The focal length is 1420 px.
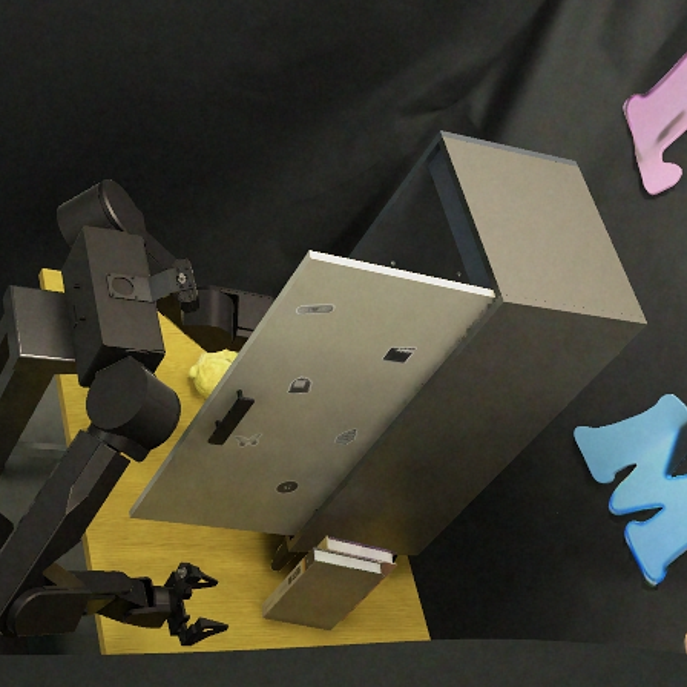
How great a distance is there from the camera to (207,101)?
342.1cm

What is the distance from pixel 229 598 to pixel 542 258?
3.232 feet

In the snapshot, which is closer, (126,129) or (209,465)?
(209,465)

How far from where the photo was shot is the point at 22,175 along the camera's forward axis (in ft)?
11.34

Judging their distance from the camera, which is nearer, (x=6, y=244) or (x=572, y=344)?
(x=572, y=344)

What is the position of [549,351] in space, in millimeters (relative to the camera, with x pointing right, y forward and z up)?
(368, 2522, -15)

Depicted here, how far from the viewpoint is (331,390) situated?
2.52 m

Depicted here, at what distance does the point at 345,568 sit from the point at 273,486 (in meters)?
0.22

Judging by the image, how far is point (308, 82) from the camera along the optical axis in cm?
344.8

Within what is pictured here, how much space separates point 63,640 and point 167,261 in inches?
51.56

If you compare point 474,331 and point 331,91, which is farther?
point 331,91

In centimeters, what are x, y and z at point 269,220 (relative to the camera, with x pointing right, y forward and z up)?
(-19.6, 372.7, 32.5)

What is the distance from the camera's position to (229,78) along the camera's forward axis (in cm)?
338.9

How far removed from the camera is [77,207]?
249.3cm

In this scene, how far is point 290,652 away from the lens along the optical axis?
1460mm

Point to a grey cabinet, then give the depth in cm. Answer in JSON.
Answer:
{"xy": [468, 250], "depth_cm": 249.2}

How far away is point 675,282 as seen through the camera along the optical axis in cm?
300.6

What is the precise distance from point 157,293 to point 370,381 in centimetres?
41.2
